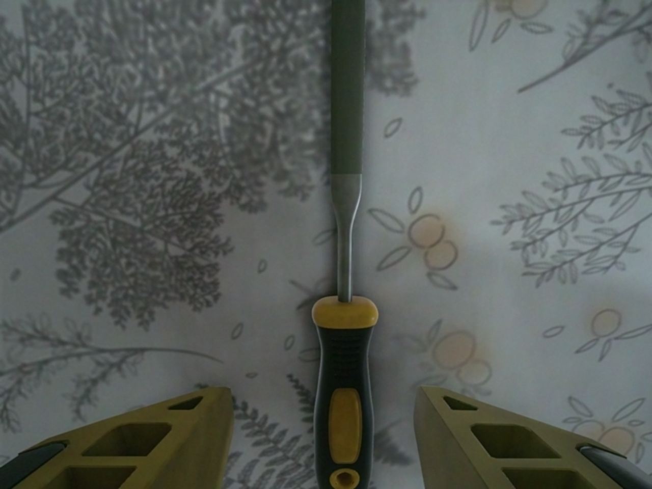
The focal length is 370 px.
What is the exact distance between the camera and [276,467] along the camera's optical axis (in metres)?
0.118

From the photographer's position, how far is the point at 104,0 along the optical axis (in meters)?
0.086

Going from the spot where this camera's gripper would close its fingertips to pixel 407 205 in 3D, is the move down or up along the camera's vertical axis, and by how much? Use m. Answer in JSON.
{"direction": "up", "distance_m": 0.050}

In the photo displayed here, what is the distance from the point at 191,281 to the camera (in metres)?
0.103

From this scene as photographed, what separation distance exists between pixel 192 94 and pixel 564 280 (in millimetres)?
110

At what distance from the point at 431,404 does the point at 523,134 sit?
69 mm

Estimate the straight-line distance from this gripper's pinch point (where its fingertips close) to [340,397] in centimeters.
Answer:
0.5

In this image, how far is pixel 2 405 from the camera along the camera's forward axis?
11.4 cm

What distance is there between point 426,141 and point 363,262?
35mm

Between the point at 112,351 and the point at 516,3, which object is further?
the point at 112,351

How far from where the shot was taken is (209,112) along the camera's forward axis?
3.62 inches

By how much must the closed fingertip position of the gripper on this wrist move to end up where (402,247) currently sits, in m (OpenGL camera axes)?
(0.022, 0.039, -0.007)

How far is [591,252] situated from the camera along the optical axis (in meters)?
0.099

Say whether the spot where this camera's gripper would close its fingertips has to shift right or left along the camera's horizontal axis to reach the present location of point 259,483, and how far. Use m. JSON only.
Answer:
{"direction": "left", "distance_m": 0.021}

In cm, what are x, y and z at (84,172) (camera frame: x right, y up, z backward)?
(-6.4, 1.9, -9.6)

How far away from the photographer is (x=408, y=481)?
118 millimetres

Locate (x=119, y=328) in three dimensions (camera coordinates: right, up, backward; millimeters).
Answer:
(-60, -25, -107)

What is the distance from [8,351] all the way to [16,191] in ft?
0.163

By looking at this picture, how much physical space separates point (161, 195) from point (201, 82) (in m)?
0.031

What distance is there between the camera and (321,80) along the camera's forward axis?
9.0 cm

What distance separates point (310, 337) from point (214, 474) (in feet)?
0.133

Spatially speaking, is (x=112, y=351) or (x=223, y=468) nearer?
(x=223, y=468)

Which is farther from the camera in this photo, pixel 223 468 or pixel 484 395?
pixel 484 395

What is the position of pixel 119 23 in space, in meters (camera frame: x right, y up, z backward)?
(-0.049, 0.053, -0.087)

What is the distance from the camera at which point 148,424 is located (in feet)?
0.229
